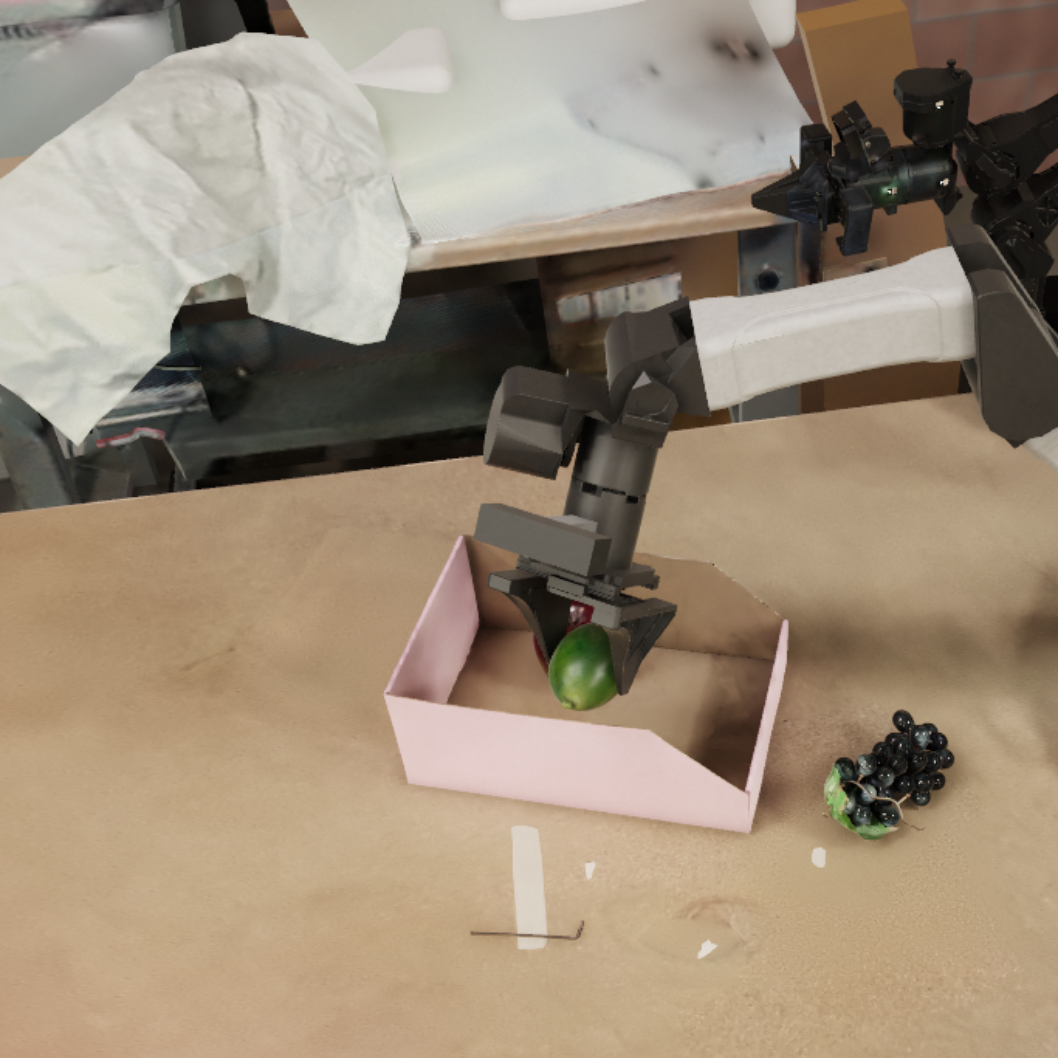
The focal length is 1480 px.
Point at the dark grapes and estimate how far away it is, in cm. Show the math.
Pixel: (862, 781)
Endpoints: (859, 835), (914, 723)
Span in the image = √((914 - 859)² + (835 - 723)²) = 125 px
Actual span ≈ 10.6 cm
Distance from the camera = focal length × actual span / span in the image = 1480 × 10.6 / 125 = 125.5 cm
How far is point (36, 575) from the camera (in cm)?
157.7
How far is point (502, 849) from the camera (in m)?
1.249
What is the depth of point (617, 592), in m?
1.026
